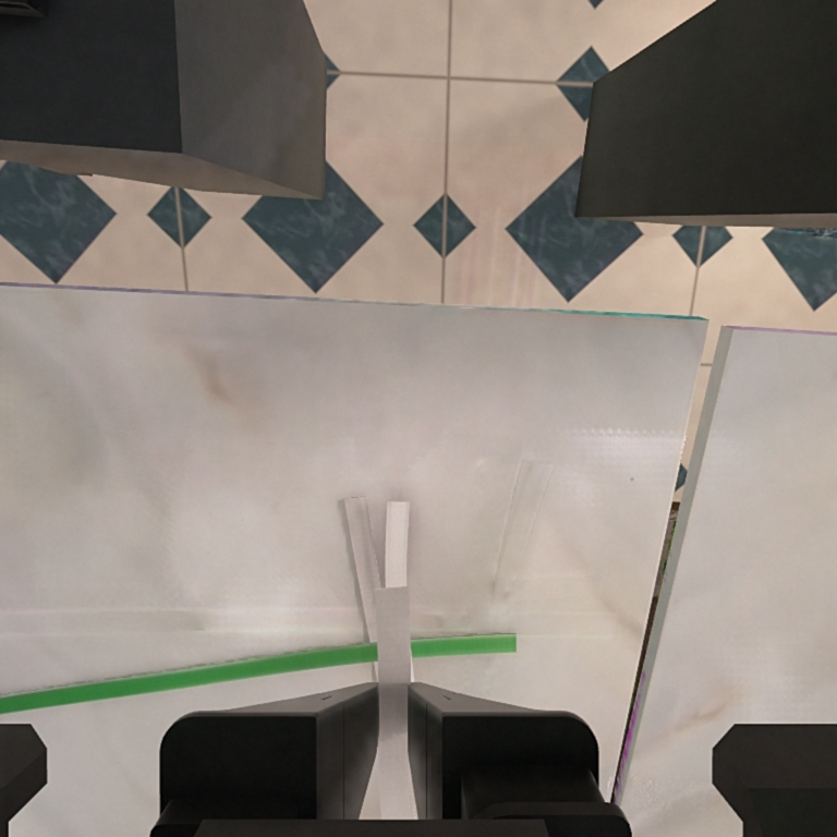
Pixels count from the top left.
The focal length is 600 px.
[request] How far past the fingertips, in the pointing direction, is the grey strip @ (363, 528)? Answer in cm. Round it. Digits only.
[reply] 8
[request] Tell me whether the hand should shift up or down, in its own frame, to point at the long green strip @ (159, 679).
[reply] down
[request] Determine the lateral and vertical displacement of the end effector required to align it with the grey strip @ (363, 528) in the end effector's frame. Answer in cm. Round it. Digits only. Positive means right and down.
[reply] [-2, -4]
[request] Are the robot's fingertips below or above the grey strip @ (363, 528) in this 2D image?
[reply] Below
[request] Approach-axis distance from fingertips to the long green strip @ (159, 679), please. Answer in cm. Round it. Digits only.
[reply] 10
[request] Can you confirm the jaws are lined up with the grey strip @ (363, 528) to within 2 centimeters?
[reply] No
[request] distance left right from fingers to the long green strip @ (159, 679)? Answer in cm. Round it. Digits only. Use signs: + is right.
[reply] -11
